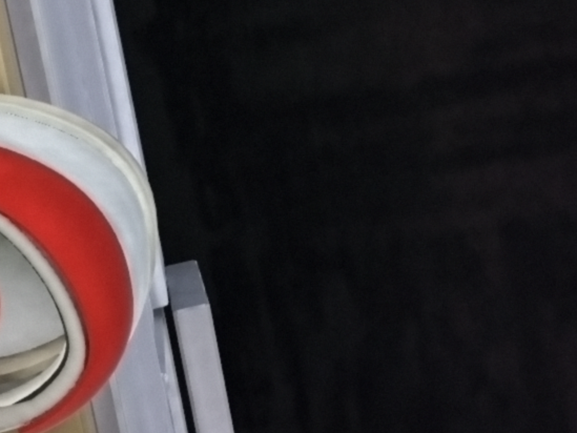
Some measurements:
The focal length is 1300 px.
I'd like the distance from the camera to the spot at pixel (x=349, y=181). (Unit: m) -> 1.190m.
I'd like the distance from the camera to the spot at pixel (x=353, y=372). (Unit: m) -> 1.225m.
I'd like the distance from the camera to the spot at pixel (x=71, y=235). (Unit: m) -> 0.231m.
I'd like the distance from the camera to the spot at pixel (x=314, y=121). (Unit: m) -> 1.176m.
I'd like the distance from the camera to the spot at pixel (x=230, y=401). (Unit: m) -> 1.215m.
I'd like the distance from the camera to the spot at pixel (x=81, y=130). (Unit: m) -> 0.277m.
